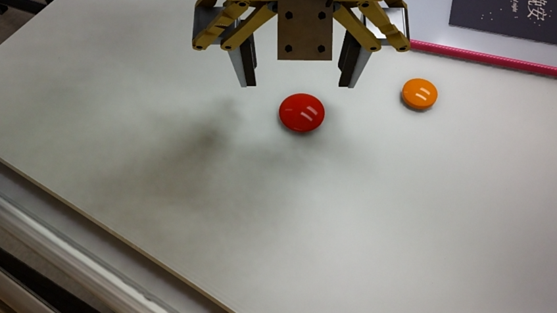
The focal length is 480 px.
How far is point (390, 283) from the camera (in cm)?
34.0
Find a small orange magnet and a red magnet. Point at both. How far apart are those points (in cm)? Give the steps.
Small orange magnet: pixel (411, 93), depth ~ 41.5 cm
Red magnet: pixel (304, 110), depth ~ 40.6 cm
Gap across the image ~ 9.3 cm
Depth gap = 41.5 - 40.6 = 0.9 cm
Distance = sqrt(gap across the image**2 + depth gap**2) = sqrt(9.3**2 + 0.9**2) = 9.3 cm
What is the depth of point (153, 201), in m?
0.375
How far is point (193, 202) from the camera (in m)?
0.374
